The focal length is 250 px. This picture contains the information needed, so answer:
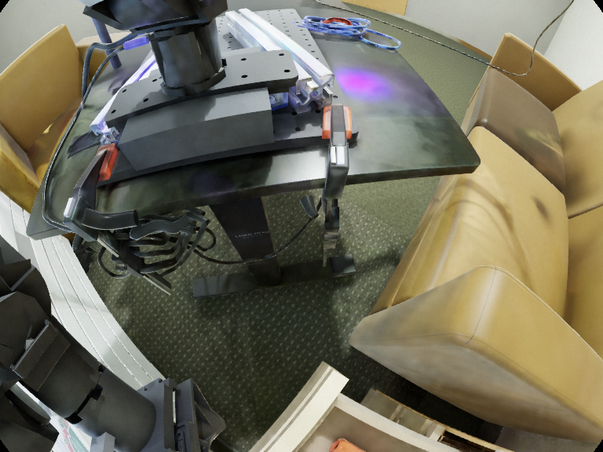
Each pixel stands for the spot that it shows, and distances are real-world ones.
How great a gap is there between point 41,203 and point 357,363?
93.2cm

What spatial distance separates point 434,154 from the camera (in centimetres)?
24.5

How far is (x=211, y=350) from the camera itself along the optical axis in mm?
791

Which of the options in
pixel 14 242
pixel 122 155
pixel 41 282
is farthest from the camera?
pixel 14 242

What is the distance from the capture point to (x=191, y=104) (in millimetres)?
195

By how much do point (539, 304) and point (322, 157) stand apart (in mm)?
314

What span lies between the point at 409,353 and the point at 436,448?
7.55 inches

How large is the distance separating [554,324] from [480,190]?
46.3 centimetres

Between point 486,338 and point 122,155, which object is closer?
point 486,338

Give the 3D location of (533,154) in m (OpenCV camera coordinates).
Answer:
(0.892, -0.276, 0.662)

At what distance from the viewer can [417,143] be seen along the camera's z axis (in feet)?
0.822

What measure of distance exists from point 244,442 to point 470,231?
95.1 cm

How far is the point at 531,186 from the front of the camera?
0.584 meters

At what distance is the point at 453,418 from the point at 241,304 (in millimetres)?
959

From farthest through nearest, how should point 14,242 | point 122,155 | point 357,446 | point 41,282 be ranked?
point 14,242 → point 357,446 → point 122,155 → point 41,282

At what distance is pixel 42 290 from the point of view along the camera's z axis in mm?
72

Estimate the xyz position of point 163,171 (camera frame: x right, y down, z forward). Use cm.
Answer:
(-14.0, -5.5, 22.8)

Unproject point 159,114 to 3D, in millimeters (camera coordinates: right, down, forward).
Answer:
(-129, -102, 192)

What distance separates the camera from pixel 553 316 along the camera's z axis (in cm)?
19.2

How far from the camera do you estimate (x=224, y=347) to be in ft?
2.618

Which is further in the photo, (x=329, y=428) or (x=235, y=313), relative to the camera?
(x=235, y=313)

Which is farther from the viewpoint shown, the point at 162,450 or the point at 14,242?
the point at 14,242

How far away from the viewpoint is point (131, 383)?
17.32 inches
